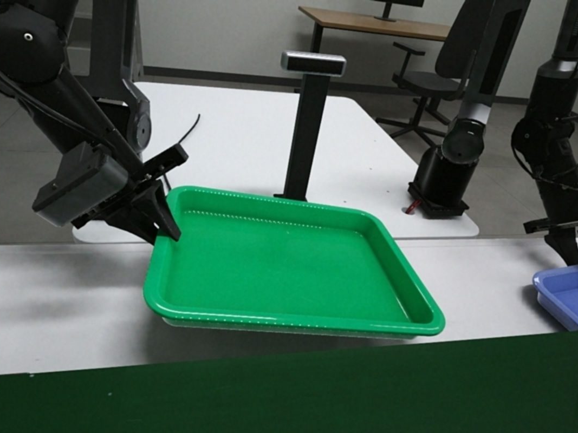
Query: Estimate the distance from the camera to the green tray at 322,268.
Result: 48.1 cm
Query: When you look at this picture and think about how far things are from the camera, which would you say is nearer, the point at 204,201 or the point at 64,356?
Result: the point at 64,356
Query: Which has the larger depth value, the point at 481,300 or the point at 24,190?
Result: the point at 24,190
